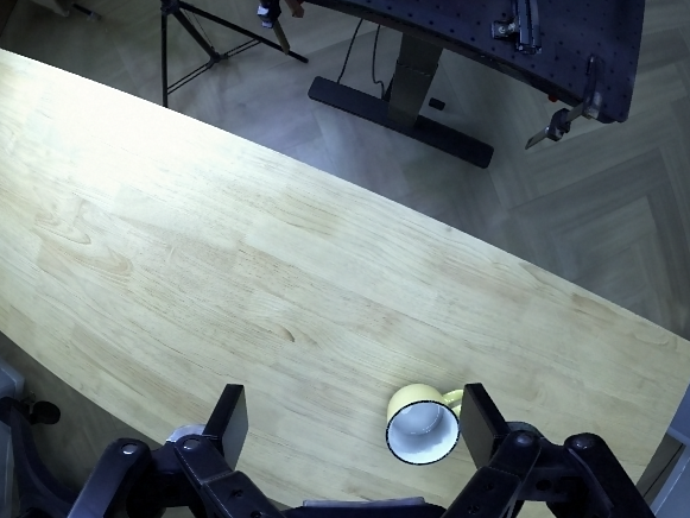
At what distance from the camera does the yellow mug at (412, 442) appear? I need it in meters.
around 0.55 m
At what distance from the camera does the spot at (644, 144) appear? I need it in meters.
around 1.21 m
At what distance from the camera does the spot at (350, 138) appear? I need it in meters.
around 1.26 m
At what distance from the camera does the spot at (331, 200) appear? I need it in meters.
around 0.58 m
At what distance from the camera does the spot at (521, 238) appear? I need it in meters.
around 1.25 m
